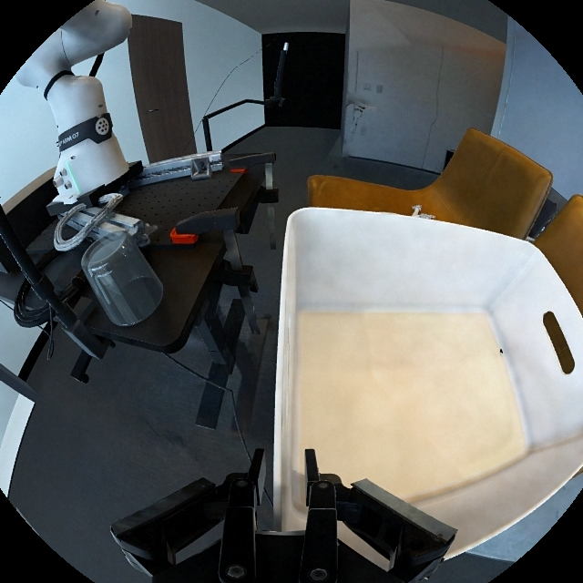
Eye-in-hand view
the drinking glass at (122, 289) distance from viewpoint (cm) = 19.0
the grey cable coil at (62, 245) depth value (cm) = 25.1
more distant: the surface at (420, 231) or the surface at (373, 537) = surface at (420, 231)
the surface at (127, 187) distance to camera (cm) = 45.1
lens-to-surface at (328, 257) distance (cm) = 27.8
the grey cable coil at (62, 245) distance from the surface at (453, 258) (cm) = 56.9
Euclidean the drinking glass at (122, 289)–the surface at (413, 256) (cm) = 32.2
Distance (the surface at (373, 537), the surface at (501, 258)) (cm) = 36.9
